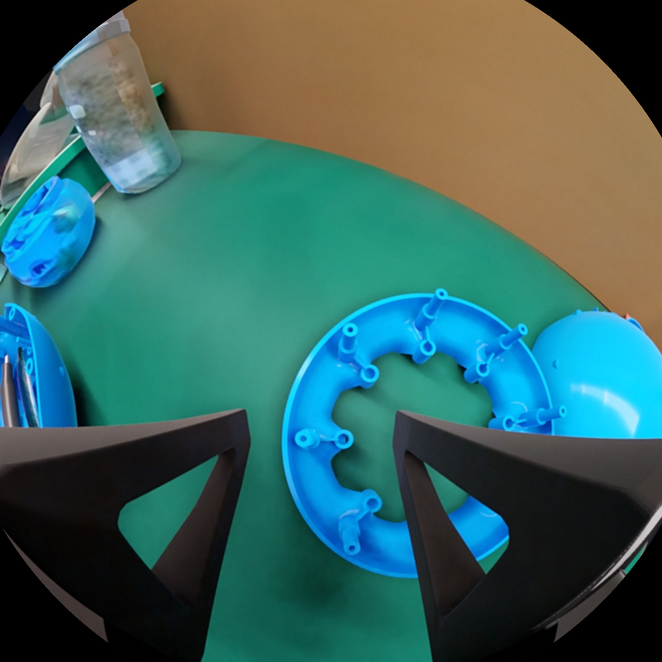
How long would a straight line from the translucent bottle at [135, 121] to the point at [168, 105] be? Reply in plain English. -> distance from the translucent bottle at [135, 121] to the point at [168, 105] is roughly 172 millimetres
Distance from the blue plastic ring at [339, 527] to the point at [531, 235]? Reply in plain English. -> The blue plastic ring at [339, 527] lies at a distance from the point at [531, 235] of about 212 millimetres.
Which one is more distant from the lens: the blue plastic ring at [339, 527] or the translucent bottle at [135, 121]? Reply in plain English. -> Measured from the camera, the farther of the blue plastic ring at [339, 527] and the translucent bottle at [135, 121] is the translucent bottle.
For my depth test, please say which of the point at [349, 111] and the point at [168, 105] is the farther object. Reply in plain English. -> Of the point at [349, 111] and the point at [168, 105], the one sitting further away is the point at [168, 105].
